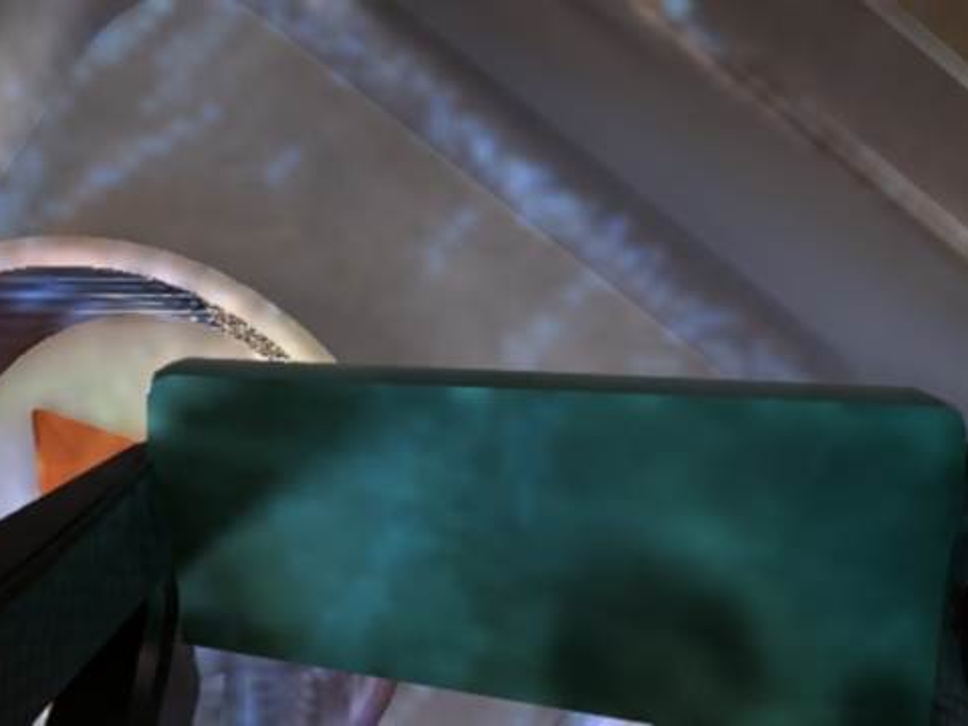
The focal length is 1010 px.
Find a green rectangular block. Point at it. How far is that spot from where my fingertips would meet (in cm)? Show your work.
Where the fingertips would meet: at (549, 507), depth ≈ 8.9 cm
Green rectangular block: at (400, 561), depth ≈ 8.3 cm
Forward = object depth - fingertip depth = 8.3 - 8.9 = -0.6 cm
Right of the fingertips ≈ -1.3 cm
Down from the fingertips ≈ 0.4 cm
Total distance = √(forward² + right² + down²) = √((-0.6)² + (-1.3)² + 0.4²) = 1.5 cm
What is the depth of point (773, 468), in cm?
8.1
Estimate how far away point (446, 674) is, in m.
0.084
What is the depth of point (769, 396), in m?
0.081
